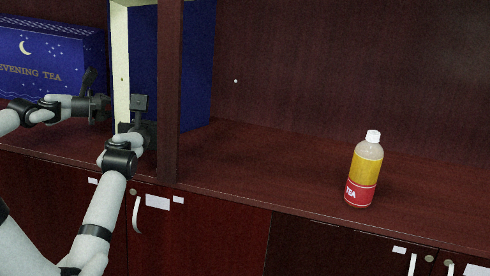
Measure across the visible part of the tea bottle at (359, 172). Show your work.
Physical span ≈ 6.4 cm
Endpoints: (349, 170), (377, 177)
Span in the image = √((377 − 349)² + (177 − 170)²) = 29 px
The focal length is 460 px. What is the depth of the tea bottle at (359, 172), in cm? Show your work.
Depth = focal length × physical span / span in the image = 460 × 6.4 / 29 = 101.5 cm
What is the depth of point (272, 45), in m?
1.31
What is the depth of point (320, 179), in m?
1.19
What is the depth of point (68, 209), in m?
1.24
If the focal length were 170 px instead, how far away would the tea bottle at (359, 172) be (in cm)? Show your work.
Depth = focal length × physical span / span in the image = 170 × 6.4 / 29 = 37.5 cm
